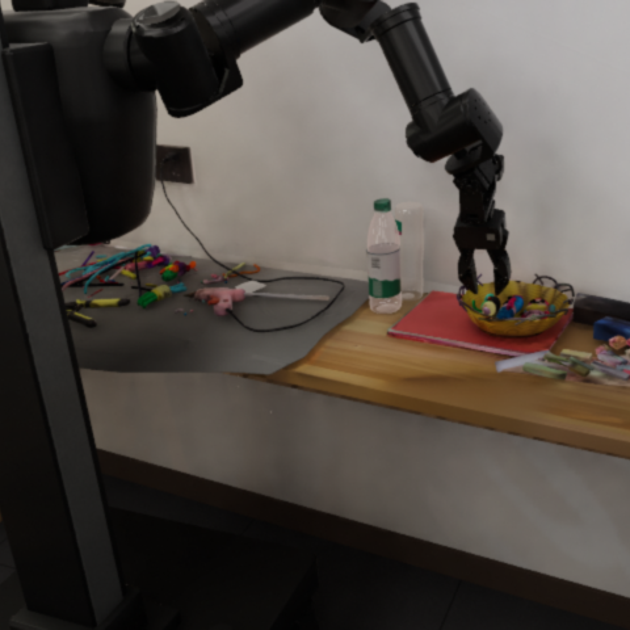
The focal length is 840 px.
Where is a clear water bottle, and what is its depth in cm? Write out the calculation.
Position in the image: (379, 280)
Endpoints: (382, 212), (385, 313)
Apparent size = √((385 − 382)² + (313 − 212)²) = 101 px
Physical size ≈ 20.2 cm
Distance from the camera = focal length × physical size ÷ apparent size = 840 × 20.2 ÷ 101 = 168.0 cm
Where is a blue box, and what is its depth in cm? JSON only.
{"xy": [607, 324], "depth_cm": 149.1}
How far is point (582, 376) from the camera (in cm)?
139.1
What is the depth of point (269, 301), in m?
1.715
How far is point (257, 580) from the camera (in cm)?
165.3
